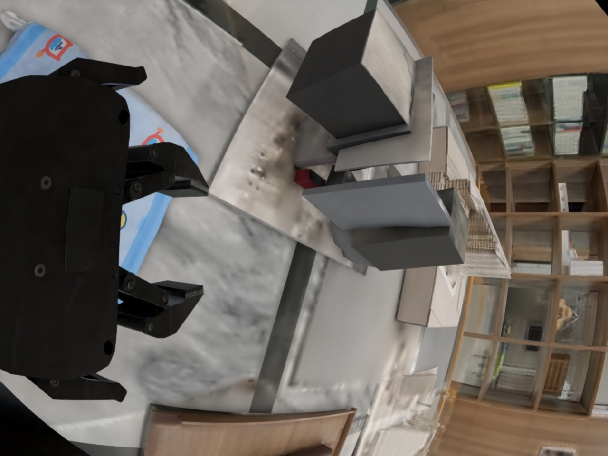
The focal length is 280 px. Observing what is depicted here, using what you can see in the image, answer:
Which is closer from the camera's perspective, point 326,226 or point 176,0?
point 176,0

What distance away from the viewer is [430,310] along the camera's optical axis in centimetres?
59.0

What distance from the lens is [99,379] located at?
0.241ft

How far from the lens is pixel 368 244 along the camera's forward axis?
14.37 inches

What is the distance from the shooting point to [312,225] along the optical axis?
1.391ft

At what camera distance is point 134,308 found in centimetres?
11.1

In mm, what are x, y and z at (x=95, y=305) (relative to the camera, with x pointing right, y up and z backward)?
(-52, -19, -55)

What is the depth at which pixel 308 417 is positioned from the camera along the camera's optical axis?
1.328 ft

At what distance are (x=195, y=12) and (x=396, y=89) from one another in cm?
28.5

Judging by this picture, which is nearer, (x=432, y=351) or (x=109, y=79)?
(x=109, y=79)

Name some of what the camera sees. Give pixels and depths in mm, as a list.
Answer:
- white architectural model [394,397]: 676 mm

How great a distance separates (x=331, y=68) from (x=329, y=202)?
16.1 centimetres

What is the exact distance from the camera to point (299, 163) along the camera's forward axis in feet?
1.271

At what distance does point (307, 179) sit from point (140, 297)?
299 mm

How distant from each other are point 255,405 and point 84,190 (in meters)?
0.412

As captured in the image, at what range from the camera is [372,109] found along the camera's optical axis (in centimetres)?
26.2

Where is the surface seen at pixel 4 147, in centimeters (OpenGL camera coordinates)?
(-5.4, 1.5, -2.8)

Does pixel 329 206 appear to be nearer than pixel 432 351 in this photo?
Yes
